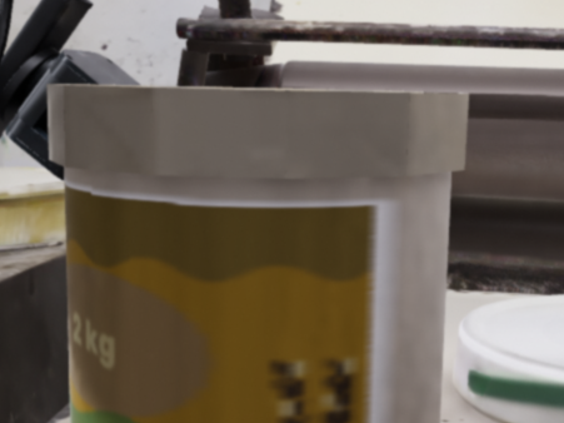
1. How far is point (390, 39) to the large white bucket near (220, 361)? Report lengths in centimeters.
approximately 34.0 centimetres
2. Judging from the image, how far is point (39, 44) from point (289, 113)? Report lengths in centimeters.
approximately 26.0 centimetres
3. Need the farther of point (295, 23) and point (54, 34) from the camera.
point (295, 23)
4. Point (289, 113) closer than point (39, 44)? (Y/N)
Y
5. If I'm looking through this camera, how far away is the large white bucket near (220, 361)? Report lengths in centimeters.
approximately 27.3 centimetres
6. What's the length of the vector from point (295, 23) to point (510, 259)? Report lengths in centimeters.
approximately 22.8 centimetres
7. depth of point (510, 259)
Report lengths in centimeters.
approximately 62.4 centimetres
